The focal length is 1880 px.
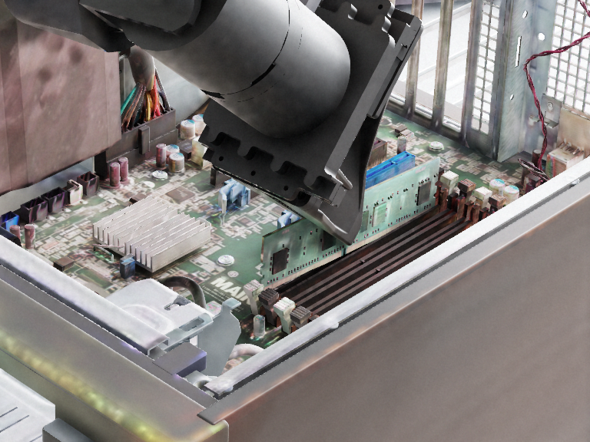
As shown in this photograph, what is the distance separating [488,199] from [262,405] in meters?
0.389

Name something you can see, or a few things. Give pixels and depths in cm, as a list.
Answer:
- green ram module (379, 208): 93.7 cm

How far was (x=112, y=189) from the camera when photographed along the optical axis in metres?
0.990

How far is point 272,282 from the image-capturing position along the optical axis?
891mm

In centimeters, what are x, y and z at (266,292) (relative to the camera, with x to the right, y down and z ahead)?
(-1.4, 3.4, 88.0)

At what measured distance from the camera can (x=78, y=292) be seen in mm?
647

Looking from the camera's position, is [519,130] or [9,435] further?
[519,130]

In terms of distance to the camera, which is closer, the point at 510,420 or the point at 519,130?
the point at 510,420

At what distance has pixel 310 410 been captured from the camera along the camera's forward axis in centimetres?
62.5

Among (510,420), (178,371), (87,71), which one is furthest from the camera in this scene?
(87,71)

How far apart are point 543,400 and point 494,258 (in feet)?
0.324

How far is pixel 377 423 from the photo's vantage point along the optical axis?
0.661 meters

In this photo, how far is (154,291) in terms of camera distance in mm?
770

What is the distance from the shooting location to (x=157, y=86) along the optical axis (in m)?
1.031

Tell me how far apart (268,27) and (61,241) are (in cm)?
22.1

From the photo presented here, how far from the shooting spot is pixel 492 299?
688mm

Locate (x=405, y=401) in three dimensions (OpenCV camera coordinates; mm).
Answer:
(39, 65, 669)

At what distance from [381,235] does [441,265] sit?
275mm
